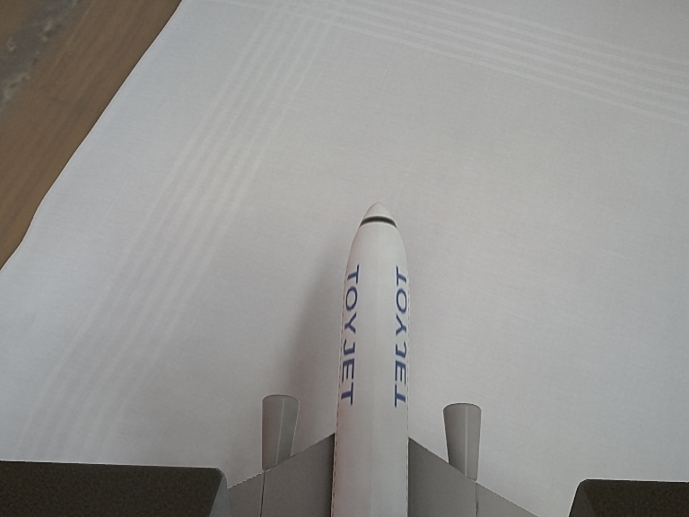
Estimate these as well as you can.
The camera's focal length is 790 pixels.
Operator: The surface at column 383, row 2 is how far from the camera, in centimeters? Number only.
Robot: 34.9
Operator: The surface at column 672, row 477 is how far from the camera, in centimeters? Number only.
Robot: 25.4
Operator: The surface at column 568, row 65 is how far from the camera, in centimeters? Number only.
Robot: 33.5
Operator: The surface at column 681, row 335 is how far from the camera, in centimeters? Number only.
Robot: 27.8
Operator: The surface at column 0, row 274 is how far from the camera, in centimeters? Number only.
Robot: 28.1
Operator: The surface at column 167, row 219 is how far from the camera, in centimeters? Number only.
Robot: 29.5
